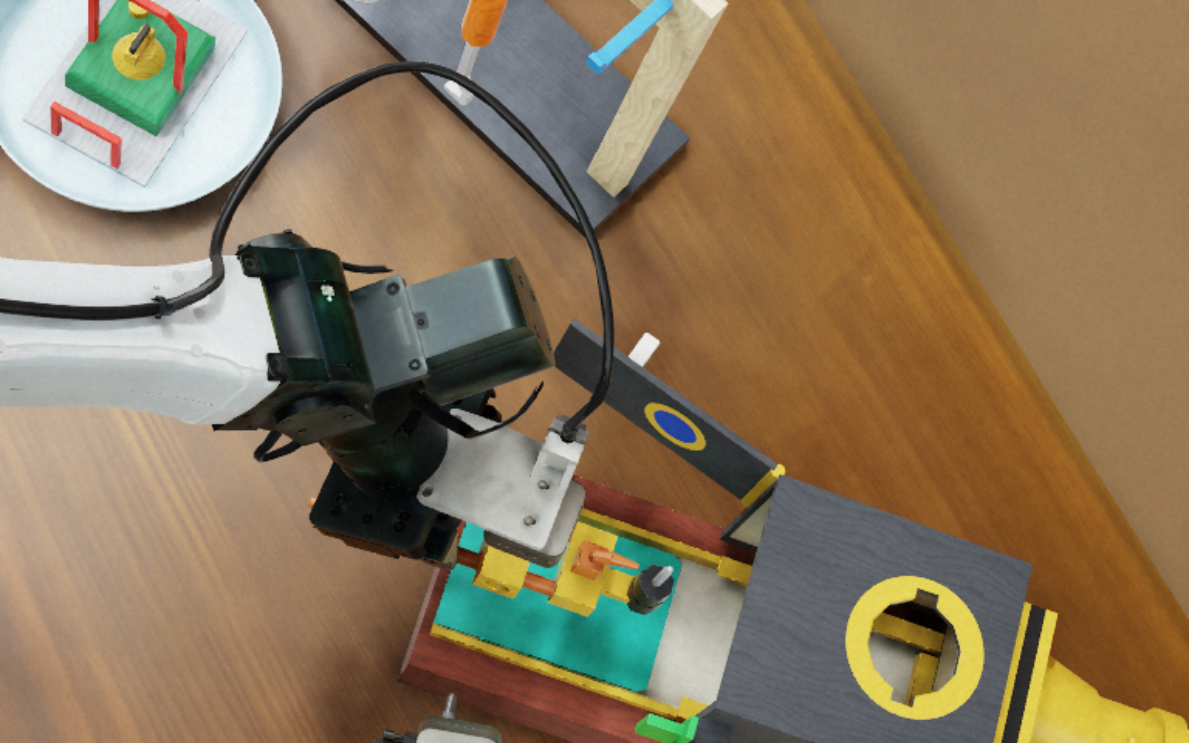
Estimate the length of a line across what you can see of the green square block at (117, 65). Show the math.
Actual size: about 8.6 cm
Edges: (75, 41), (196, 109)
Size in pixels = sqrt((196 - 75)^2 + (109 - 41)^2) = 139 px
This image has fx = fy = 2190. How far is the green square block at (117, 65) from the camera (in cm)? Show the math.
Depth = focal length * actual size / size in pixels = 2190 * 8.6 / 139 = 135.5 cm
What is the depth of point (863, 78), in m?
1.47
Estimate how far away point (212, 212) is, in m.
1.35
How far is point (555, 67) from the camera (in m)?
1.42
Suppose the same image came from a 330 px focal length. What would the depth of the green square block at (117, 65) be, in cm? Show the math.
Depth = focal length * actual size / size in pixels = 330 * 8.6 / 139 = 20.4 cm
